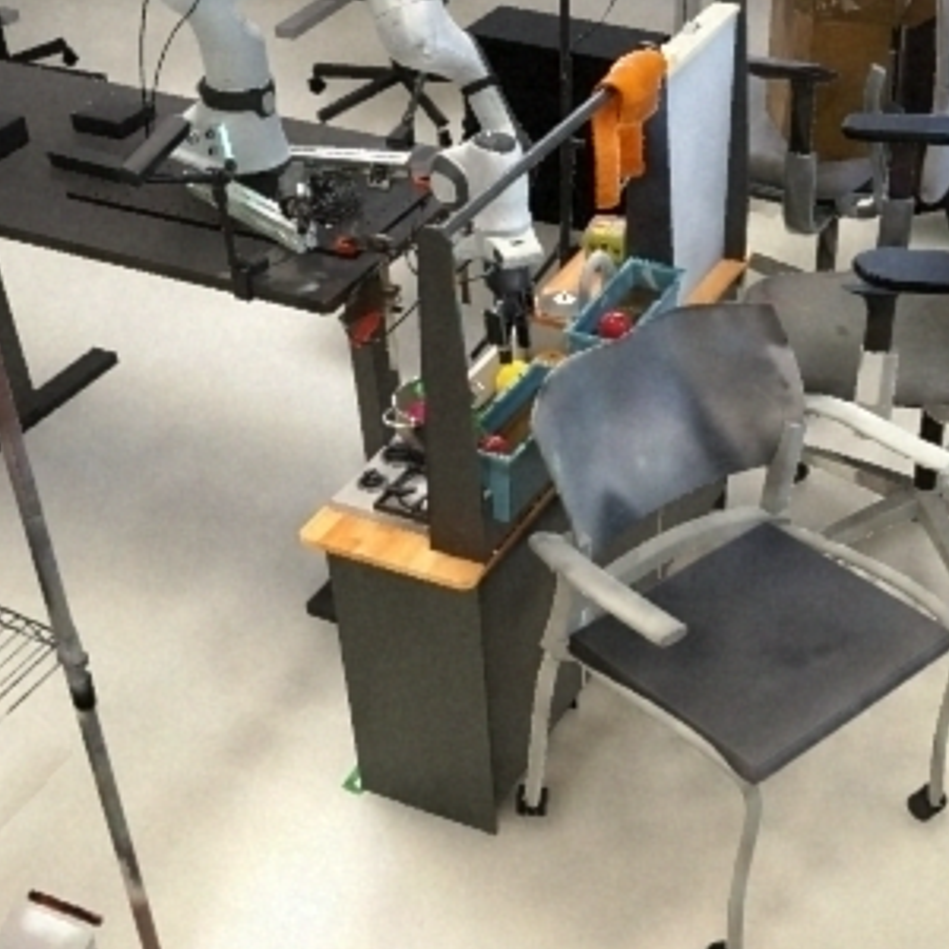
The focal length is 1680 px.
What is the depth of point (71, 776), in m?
2.912
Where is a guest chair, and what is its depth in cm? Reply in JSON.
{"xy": [741, 646], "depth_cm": 247.4}
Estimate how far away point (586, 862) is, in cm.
275.4
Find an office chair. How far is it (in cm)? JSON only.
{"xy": [871, 349], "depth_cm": 282.8}
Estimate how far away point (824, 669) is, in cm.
243.6
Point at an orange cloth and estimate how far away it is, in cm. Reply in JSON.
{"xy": [618, 121], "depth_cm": 248.8}
